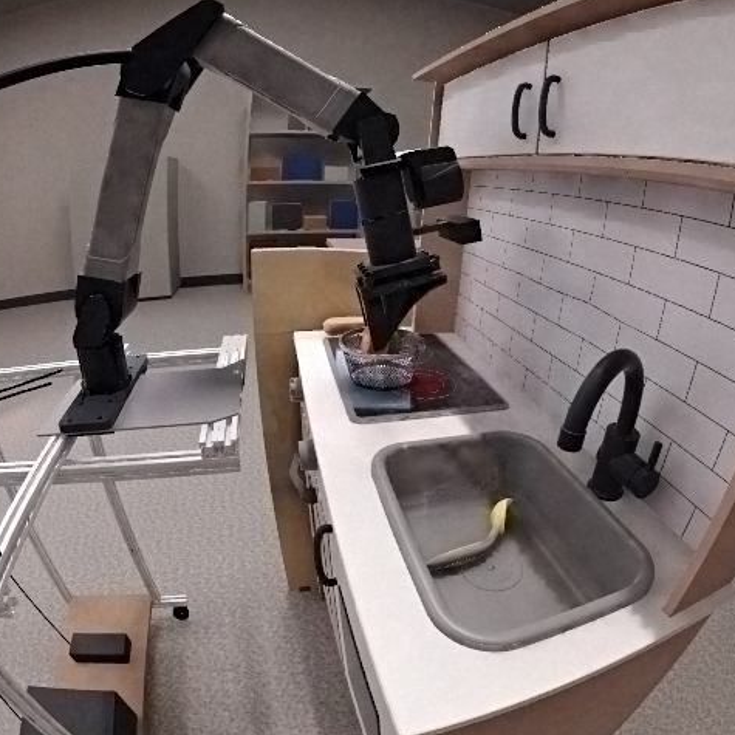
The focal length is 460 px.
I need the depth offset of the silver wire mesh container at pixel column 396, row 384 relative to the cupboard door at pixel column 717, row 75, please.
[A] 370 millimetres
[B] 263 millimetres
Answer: [A]
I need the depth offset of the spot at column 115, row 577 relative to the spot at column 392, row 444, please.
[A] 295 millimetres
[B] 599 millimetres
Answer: [B]
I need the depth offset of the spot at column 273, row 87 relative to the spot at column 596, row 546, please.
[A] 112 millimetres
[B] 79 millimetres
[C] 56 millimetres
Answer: [B]
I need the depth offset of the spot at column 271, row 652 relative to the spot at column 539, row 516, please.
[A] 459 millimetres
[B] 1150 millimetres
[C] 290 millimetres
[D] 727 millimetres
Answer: [A]
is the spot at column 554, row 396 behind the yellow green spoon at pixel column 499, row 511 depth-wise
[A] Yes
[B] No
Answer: [A]
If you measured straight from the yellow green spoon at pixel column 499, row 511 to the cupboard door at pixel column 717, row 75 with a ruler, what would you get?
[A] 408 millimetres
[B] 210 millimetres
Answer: [A]
